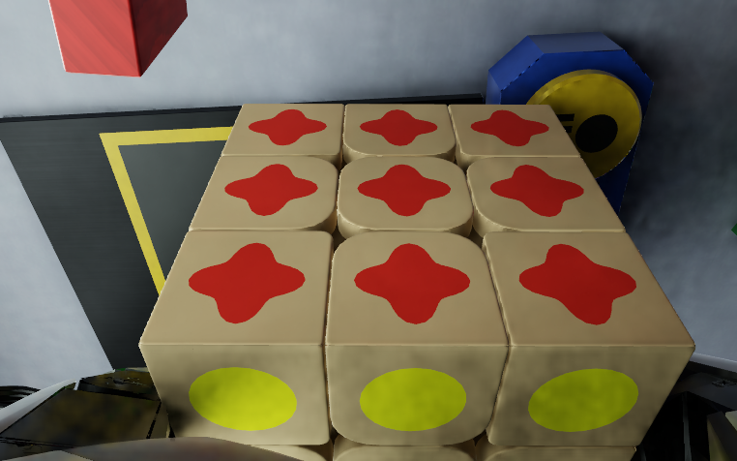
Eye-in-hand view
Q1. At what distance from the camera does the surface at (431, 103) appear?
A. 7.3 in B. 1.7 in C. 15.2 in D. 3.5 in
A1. A

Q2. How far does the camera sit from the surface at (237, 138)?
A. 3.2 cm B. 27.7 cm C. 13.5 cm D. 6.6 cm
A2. C

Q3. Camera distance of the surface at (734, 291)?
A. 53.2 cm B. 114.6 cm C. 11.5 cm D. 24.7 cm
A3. D

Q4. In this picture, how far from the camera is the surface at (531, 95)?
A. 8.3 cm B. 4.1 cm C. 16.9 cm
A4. C

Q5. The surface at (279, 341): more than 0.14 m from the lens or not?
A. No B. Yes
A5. A

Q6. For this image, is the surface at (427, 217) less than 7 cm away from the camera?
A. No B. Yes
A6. A

